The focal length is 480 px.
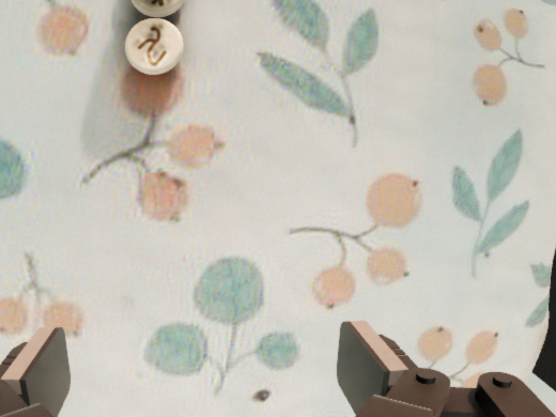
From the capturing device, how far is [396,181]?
0.734 ft

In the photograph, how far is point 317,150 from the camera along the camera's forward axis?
21.5 centimetres

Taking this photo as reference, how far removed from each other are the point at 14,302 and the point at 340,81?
18.4 centimetres

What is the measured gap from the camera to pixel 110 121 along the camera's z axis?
0.645ft

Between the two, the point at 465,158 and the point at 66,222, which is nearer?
the point at 66,222

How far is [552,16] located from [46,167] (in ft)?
0.888

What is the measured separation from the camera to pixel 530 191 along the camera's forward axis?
0.236 meters

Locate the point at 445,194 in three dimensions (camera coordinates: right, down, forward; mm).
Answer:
(83, -8, 229)

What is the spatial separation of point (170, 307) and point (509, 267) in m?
0.181

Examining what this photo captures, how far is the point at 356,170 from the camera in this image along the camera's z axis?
220mm

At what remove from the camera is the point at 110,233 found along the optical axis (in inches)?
8.05

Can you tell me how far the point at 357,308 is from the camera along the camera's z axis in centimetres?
23.2

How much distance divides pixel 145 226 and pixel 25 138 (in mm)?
68

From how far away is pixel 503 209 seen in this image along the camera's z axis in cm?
23.5

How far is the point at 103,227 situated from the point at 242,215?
6.3 cm

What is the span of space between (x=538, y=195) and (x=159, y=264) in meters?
0.201

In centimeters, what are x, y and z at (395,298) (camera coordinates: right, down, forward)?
(6.0, 4.5, 23.5)

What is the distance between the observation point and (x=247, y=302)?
8.72 inches

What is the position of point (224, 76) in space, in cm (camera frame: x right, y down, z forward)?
(-2.3, -5.8, 20.2)
